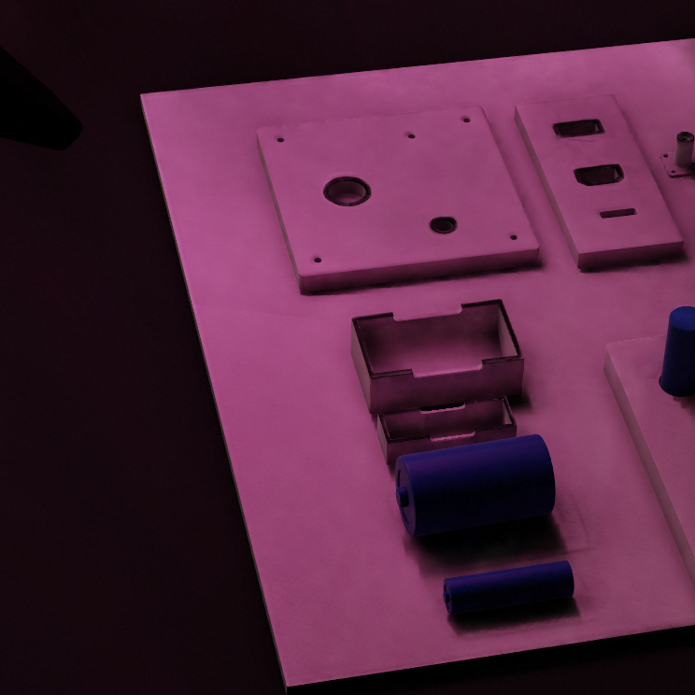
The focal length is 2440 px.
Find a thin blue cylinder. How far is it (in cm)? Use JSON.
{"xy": [489, 586], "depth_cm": 93.8}
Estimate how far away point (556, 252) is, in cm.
110.7
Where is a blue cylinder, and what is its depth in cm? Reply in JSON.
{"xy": [689, 325], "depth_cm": 99.9}
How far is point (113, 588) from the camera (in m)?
0.955
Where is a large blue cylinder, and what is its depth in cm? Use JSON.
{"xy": [528, 472], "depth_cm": 96.2}
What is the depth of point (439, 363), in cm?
104.8
